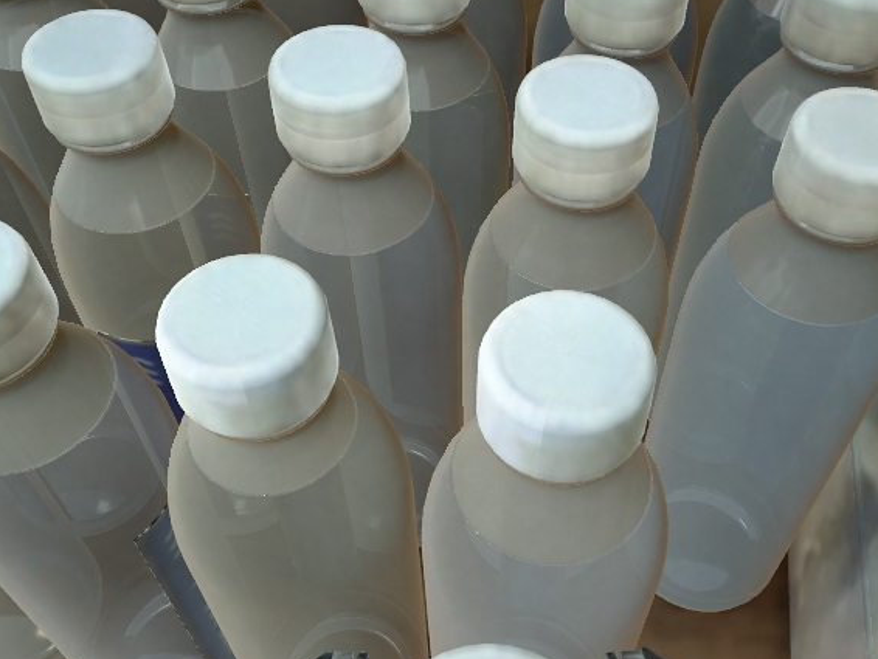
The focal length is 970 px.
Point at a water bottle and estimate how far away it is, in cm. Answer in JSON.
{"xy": [804, 380], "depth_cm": 23.8}
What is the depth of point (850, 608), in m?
0.28
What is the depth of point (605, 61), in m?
0.22
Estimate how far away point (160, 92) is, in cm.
23.4
